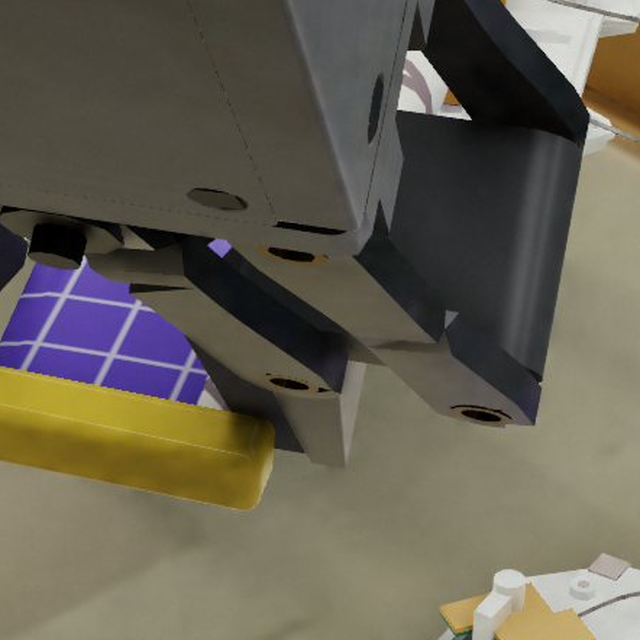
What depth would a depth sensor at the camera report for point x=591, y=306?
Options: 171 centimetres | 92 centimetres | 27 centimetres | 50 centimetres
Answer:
50 centimetres
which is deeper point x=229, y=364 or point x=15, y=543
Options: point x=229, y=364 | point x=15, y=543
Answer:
point x=15, y=543
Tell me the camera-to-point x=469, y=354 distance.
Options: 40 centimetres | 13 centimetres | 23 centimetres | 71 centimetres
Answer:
23 centimetres
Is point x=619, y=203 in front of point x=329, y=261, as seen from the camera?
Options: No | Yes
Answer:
No
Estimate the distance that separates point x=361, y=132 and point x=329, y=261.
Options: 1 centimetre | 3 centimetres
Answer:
3 centimetres
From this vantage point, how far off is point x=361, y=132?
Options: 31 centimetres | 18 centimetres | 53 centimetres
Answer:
18 centimetres
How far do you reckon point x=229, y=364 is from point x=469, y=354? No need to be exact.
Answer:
3 centimetres.
